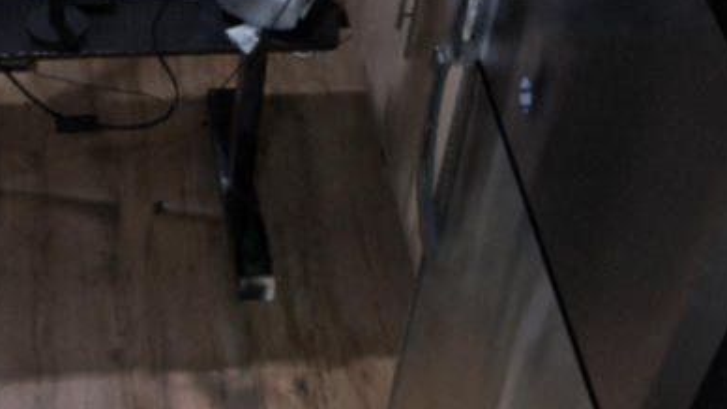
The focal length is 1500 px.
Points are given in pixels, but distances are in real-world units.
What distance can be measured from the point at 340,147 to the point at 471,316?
1.52 m

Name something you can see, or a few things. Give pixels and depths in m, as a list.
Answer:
- freezer door [615,104]: 1.636 m

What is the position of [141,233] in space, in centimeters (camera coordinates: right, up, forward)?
(-50.6, -6.5, 338.9)

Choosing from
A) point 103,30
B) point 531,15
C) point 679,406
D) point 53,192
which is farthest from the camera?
point 53,192

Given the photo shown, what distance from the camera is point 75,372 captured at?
309.0 cm

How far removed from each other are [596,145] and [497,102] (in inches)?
14.43

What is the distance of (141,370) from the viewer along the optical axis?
3.12 metres

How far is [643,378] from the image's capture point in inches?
62.45

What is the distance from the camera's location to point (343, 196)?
3.55 meters

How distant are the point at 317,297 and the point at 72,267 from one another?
551 millimetres

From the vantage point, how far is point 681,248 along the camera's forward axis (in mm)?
1483

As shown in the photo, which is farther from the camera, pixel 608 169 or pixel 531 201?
pixel 531 201

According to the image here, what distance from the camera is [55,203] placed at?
3420 mm

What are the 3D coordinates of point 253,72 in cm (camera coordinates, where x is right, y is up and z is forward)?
(-23.1, 27.8, 315.8)

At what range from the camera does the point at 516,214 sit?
6.489 feet

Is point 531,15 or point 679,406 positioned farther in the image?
point 531,15

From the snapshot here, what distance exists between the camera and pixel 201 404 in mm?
3075

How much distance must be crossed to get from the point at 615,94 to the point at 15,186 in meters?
2.10
